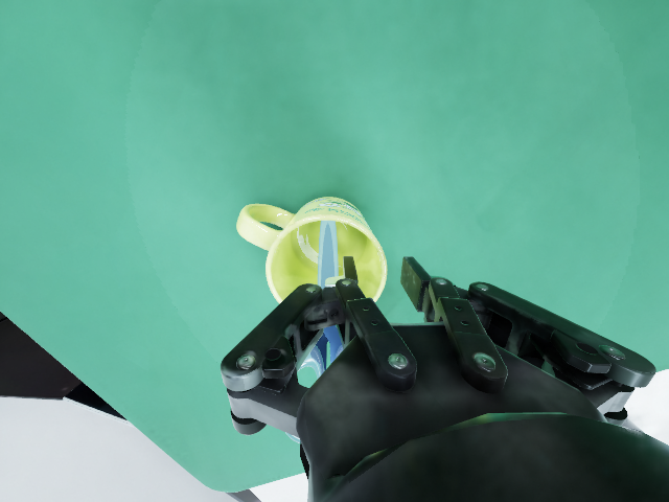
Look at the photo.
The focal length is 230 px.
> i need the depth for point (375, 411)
0.060 metres
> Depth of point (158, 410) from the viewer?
0.351 metres
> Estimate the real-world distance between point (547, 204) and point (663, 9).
0.159 metres
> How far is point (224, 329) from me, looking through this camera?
0.297 metres
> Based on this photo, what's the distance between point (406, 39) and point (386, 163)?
0.096 metres
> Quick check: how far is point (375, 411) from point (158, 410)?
0.449 metres
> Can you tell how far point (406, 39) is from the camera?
0.191 metres
